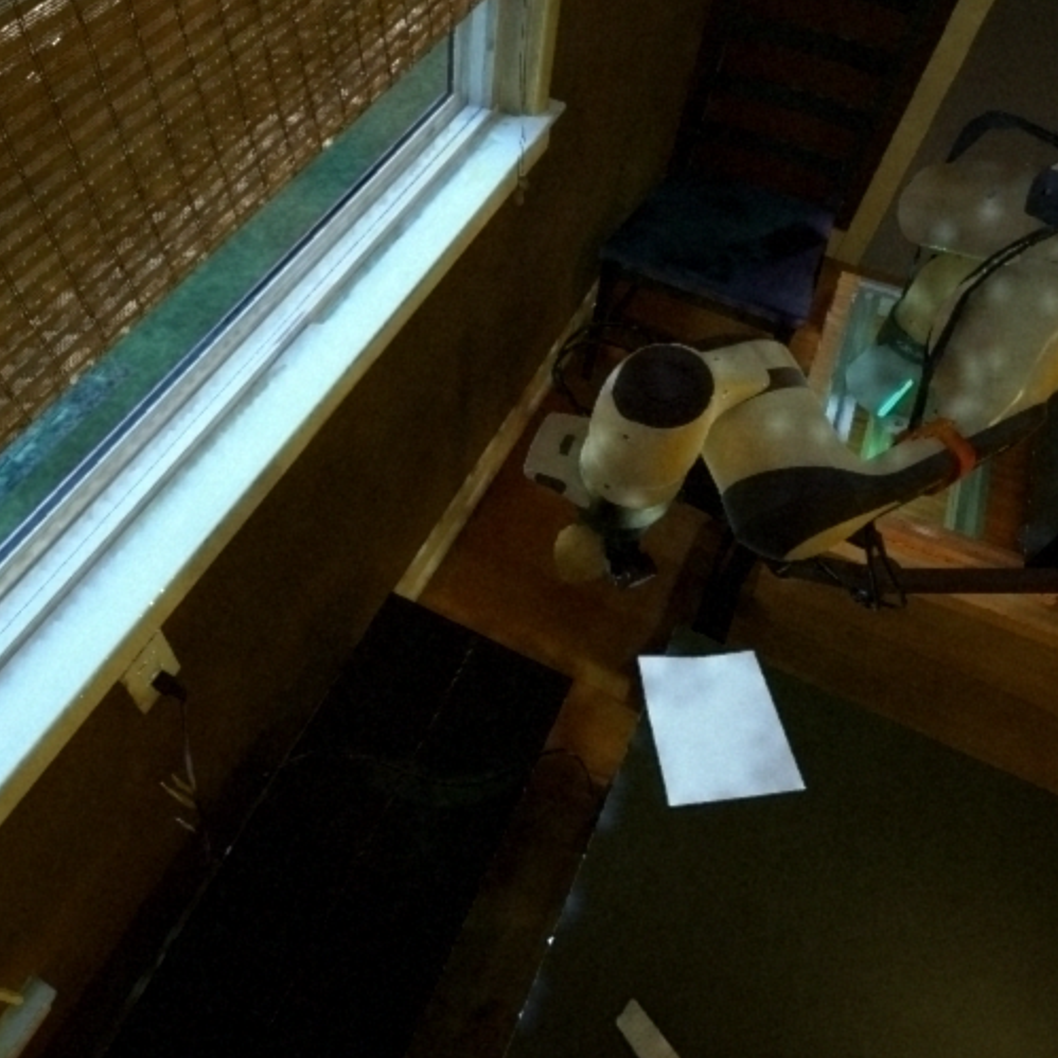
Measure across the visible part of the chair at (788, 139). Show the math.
Real span ≈ 41.5 cm
Edge pixels: (693, 100), (858, 168)
Span in pixels = √((858 - 693)² + (168 - 100)²) = 178 px
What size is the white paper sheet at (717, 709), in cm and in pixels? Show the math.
Real span ≈ 17.7 cm
Edge pixels: (706, 657), (737, 796)
Span in pixels = √((737 - 706)² + (796 - 657)²) = 142 px
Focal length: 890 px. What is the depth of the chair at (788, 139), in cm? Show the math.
Distance = focal length × real span / span in pixels = 890 × 41.5 / 178 = 207.5 cm
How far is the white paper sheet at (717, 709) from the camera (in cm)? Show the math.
Distance = focal length × real span / span in pixels = 890 × 17.7 / 142 = 110.9 cm
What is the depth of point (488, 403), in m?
2.053
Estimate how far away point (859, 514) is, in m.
0.639
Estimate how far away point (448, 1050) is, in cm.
155.2
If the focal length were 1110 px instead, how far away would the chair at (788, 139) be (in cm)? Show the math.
Distance = focal length × real span / span in pixels = 1110 × 41.5 / 178 = 258.8 cm
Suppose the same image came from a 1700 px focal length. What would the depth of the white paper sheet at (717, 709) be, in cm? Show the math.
Distance = focal length × real span / span in pixels = 1700 × 17.7 / 142 = 211.9 cm
